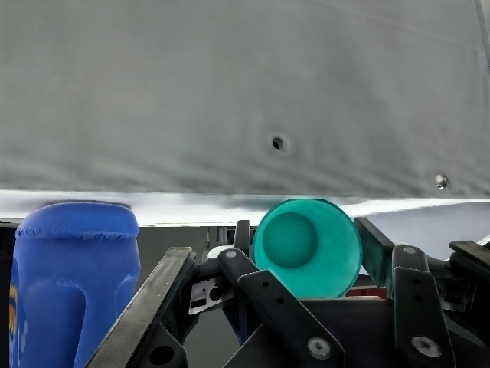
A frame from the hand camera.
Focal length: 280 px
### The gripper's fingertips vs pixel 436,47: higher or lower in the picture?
lower

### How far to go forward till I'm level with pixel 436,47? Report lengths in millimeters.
11 millimeters

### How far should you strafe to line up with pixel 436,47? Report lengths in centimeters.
7.0 centimeters to the right

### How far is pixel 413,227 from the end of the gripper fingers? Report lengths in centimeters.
9.9 centimeters

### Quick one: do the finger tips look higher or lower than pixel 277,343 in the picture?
higher

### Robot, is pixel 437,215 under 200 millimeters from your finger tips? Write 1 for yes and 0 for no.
1

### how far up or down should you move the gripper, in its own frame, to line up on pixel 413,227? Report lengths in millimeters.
14 millimeters down

